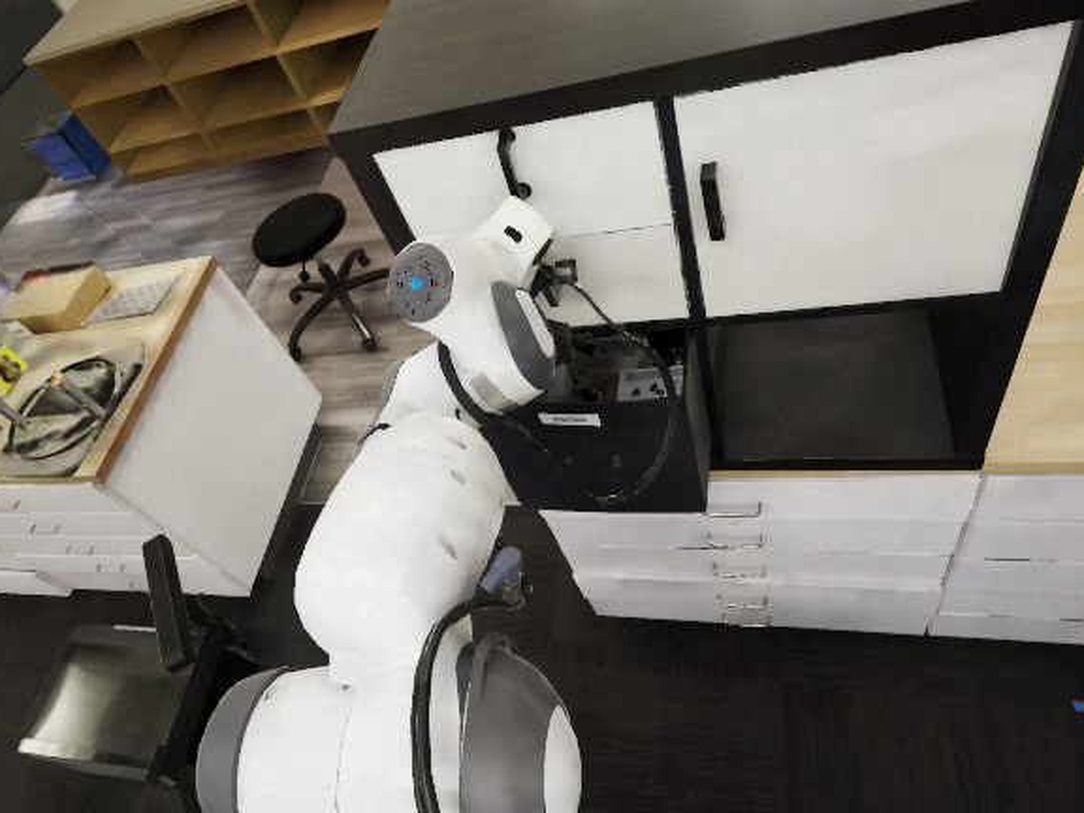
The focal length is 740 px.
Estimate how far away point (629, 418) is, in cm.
101.3
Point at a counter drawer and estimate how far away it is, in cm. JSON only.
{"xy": [853, 535], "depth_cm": 139.7}
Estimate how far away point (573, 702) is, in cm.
198.2
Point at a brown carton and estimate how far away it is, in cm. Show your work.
Pixel: (81, 283)
Opposite edges: (0, 307), (109, 292)
Span in the image = √((109 − 0)² + (307 − 292)²) = 110 px
Real span ≈ 33.0 cm
Distance from the camera = focal length × real span ÷ span in the image = 740 × 33.0 ÷ 110 = 222.0 cm
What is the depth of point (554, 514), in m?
1.545
